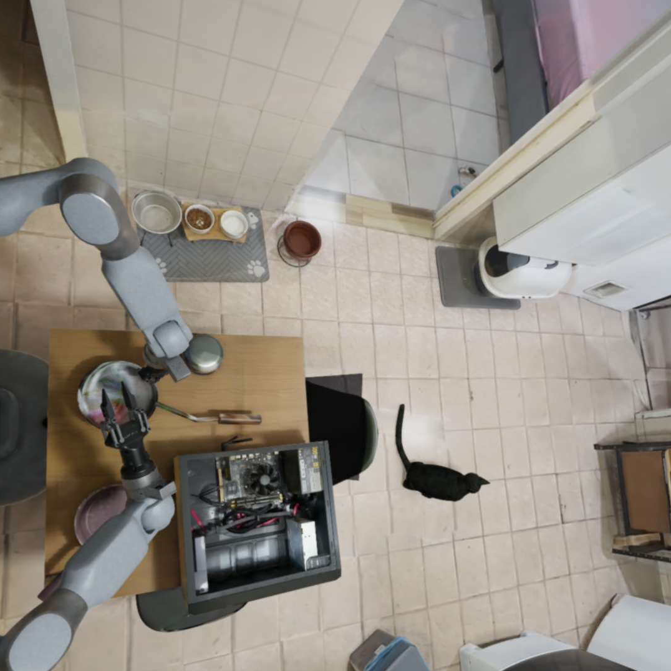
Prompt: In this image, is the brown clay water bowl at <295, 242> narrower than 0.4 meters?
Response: yep

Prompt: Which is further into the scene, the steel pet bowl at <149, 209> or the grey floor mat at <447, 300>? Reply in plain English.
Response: Probably the grey floor mat.

